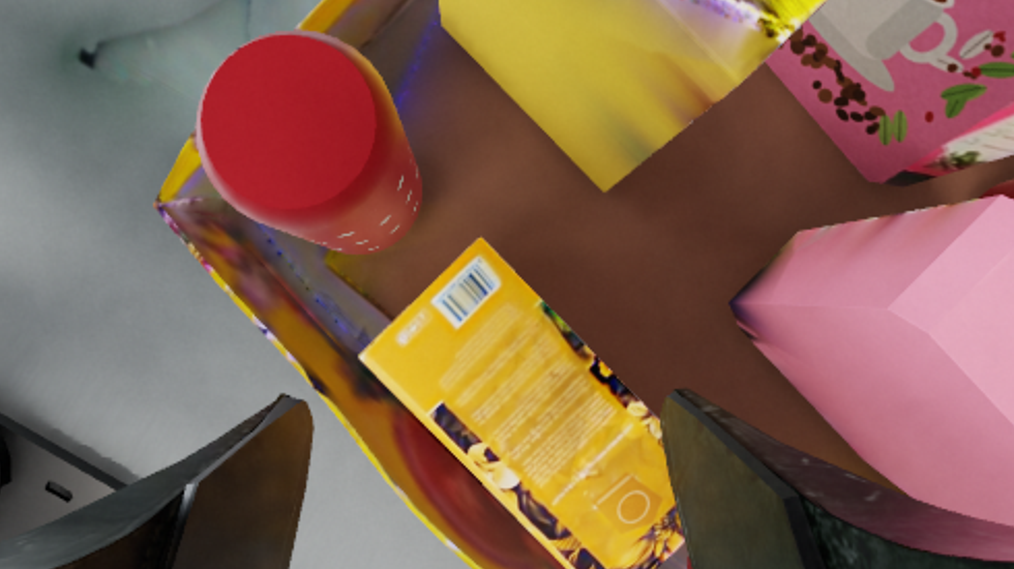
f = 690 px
I'm trying to tell which is farther from the camera, the orange flower box at pixel (582,493) or the red cylinder at pixel (282,94).

The orange flower box.

How broad is the red cylinder at pixel (282,94)?

5.6 cm.

How long would a straight line from the orange flower box at pixel (582,493) to the red cylinder at pixel (282,94) be?

16.5 cm.

